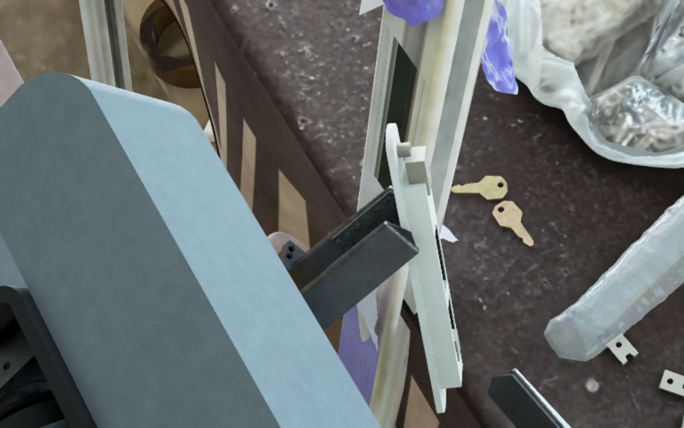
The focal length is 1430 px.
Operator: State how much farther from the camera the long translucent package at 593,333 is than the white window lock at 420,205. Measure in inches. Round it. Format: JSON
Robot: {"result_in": 10}
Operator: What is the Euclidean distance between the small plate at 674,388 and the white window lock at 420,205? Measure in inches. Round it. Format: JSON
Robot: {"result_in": 14}
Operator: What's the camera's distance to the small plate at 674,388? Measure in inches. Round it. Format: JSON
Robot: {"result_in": 41}
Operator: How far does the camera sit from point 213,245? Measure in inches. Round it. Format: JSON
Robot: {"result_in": 13}
